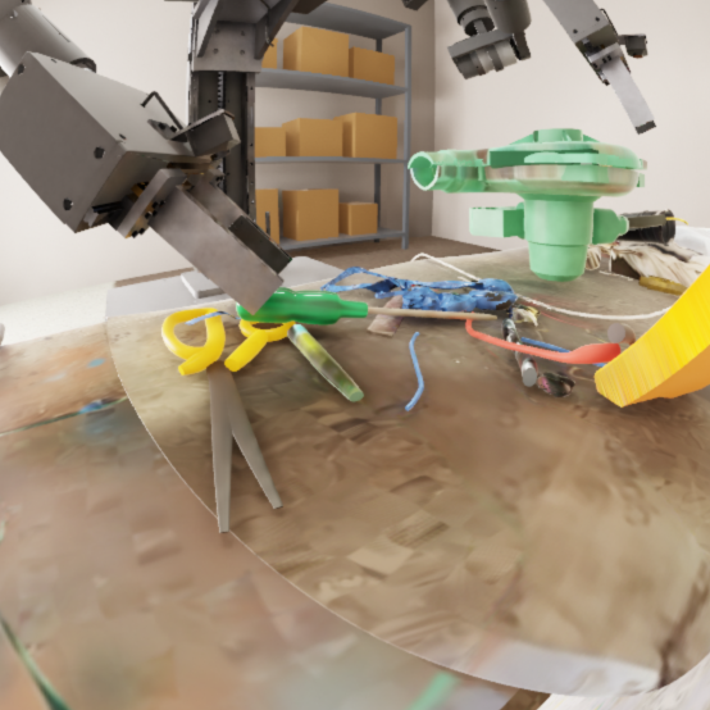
> Distance of the green handled screwdriver at (299,308) relative to the green blower housing at (569,208)?
23.9 cm
> Find the depth of the yellow handled scissors at (223,418).
15.1 cm
> What is the distance between the camera and the green handled screwdriver at (299,308)?
22.6 cm
> Please tell me the depth of the crumpled blue tape at (491,294) as seen from the camera.
26.1 cm
> The multimeter at (670,354) closer than the green blower housing at (569,208)?
yep
